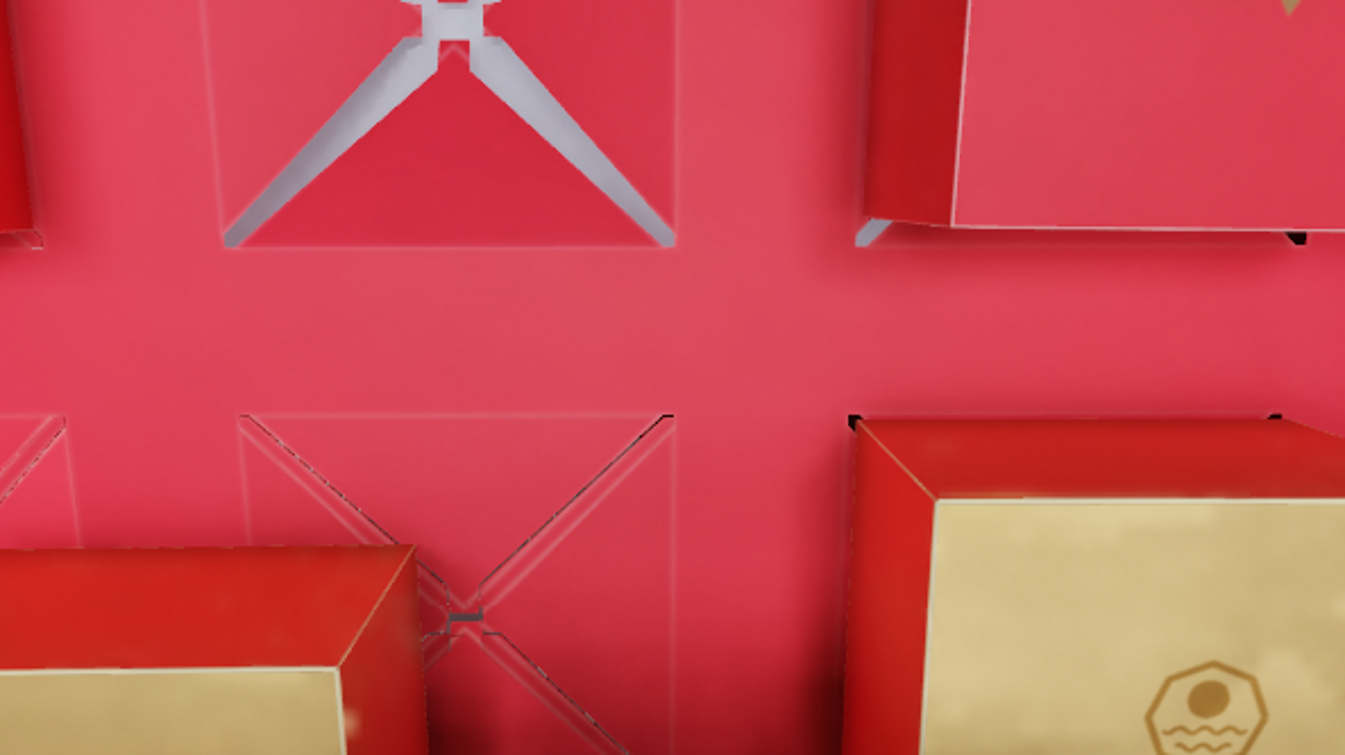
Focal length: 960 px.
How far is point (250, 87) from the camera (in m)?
0.168
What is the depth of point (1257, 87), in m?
0.118
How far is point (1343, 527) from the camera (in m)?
0.130
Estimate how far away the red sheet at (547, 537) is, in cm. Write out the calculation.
Actual size ≈ 5.2 cm
Opposite edges: (480, 605), (668, 417)
Size in pixels = √((668 - 480)² + (605 - 417)²) = 266 px
Distance from the camera = focal length × actual size / size in pixels = 960 × 5.2 / 266 = 18.8 cm
